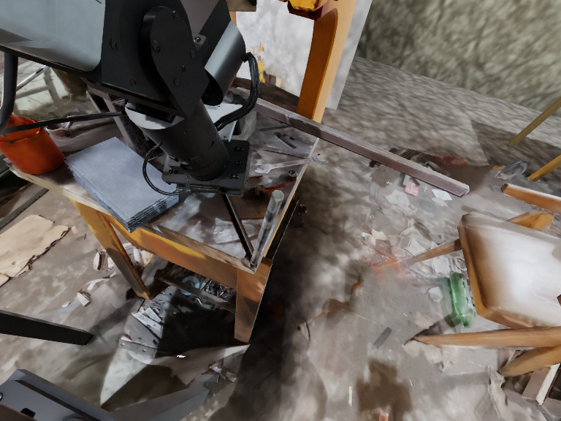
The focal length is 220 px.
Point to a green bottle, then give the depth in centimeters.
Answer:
(456, 282), 120.7 centimeters

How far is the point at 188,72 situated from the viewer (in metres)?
0.14

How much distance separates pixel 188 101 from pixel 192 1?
0.10 metres

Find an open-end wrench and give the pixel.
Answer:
[266,168]

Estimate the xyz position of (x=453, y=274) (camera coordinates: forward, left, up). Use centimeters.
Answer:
(124.7, -101.5, -37.4)

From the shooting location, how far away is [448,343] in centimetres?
95.7

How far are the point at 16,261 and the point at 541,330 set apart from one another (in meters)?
2.09

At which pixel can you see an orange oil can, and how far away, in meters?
(33, 153), 0.398 meters

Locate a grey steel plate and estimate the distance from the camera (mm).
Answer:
[126,166], 421 mm

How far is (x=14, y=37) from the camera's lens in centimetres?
7.6

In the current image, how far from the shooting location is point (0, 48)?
105 millimetres

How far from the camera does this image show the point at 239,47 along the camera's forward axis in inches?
8.31

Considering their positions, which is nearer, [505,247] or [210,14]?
[210,14]

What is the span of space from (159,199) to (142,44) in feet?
1.04

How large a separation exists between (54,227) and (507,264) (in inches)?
81.09

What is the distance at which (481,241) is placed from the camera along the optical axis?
0.88m

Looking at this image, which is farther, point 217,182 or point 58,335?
point 58,335

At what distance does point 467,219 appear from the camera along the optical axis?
95.1cm

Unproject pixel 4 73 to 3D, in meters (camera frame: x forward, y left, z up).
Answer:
(0.132, 0.159, 0.079)

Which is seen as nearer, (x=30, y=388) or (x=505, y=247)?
(x=30, y=388)

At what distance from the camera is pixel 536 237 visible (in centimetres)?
88.5
